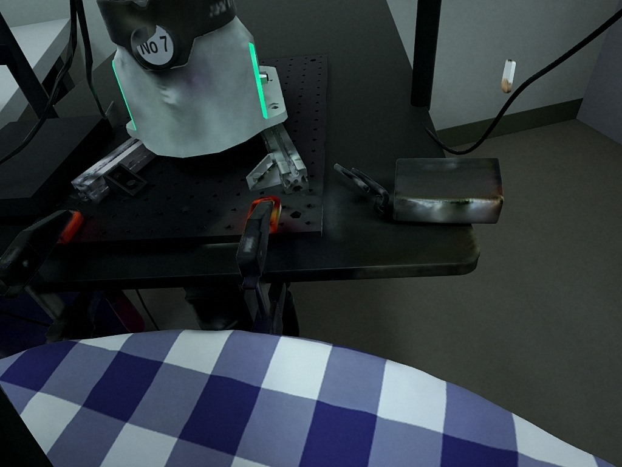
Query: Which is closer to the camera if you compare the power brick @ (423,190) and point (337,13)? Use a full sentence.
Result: Of the power brick @ (423,190) and point (337,13), the camera is closer to the power brick @ (423,190).
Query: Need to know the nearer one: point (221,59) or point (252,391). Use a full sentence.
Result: Of point (221,59) and point (252,391), the one in front from the camera's view is point (252,391).
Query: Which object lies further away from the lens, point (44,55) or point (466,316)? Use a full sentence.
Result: Seen from the camera, of point (44,55) and point (466,316) the further one is point (466,316).
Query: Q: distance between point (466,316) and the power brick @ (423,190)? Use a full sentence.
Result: The direct distance between point (466,316) and the power brick @ (423,190) works out to 923 millimetres.
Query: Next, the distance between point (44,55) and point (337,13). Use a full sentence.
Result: Measured point to point, point (44,55) and point (337,13) are 673 millimetres apart.
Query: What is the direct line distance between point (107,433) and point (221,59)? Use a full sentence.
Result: The distance of point (107,433) from point (221,59) is about 319 millimetres.
